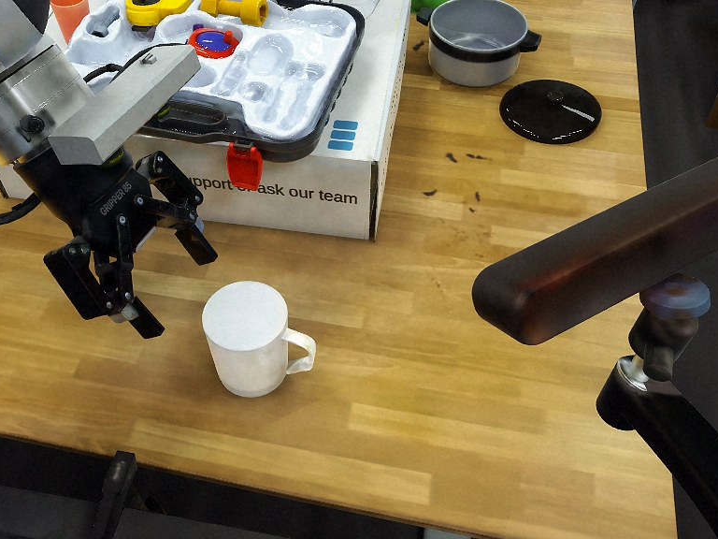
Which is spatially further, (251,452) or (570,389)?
(570,389)

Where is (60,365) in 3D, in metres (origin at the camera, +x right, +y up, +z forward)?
(-0.278, -0.089, 0.677)

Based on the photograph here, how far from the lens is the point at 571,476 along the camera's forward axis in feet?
2.04

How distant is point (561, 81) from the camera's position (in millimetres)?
952

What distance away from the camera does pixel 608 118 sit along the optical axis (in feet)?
3.03

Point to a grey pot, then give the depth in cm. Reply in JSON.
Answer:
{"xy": [476, 32], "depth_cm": 101.4}

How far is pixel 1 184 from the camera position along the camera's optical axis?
2.639 ft

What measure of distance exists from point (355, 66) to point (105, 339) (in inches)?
15.13

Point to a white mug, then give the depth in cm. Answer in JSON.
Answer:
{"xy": [234, 313], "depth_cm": 61.9}

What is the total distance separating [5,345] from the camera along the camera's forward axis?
2.262ft

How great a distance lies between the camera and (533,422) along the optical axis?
653 mm

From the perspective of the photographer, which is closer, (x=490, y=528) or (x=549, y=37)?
(x=490, y=528)

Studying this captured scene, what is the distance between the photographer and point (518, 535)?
589 millimetres

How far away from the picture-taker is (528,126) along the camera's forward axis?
894 millimetres

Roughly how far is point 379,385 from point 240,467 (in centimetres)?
14.4

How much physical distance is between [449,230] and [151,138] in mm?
322

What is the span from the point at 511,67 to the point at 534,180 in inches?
7.25

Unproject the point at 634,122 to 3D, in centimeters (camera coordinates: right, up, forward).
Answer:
(33.6, 18.0, 91.9)

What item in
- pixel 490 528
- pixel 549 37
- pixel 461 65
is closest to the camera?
pixel 490 528
